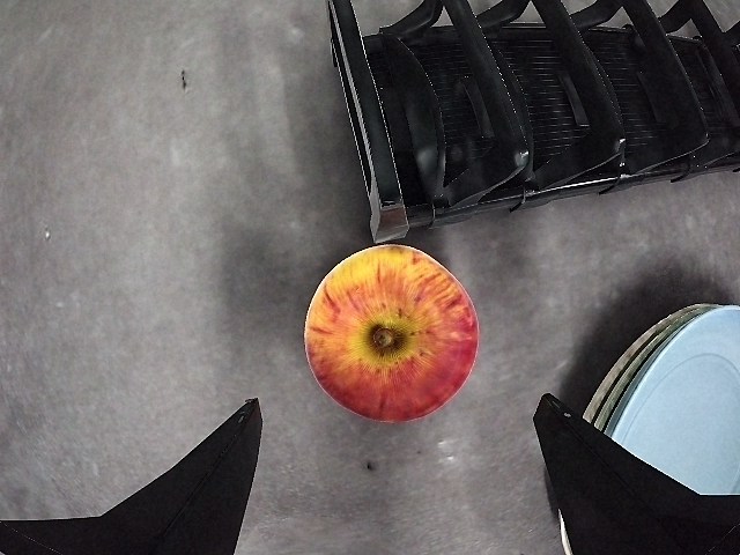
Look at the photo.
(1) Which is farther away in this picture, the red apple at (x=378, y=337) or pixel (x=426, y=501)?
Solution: pixel (x=426, y=501)
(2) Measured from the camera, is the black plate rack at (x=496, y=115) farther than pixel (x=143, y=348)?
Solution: no
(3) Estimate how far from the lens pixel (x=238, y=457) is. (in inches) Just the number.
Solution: 3.5
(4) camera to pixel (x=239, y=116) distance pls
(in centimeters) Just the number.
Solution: 19.9
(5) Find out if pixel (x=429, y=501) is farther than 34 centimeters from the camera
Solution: no
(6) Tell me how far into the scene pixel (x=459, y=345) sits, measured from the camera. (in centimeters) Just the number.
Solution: 12.7
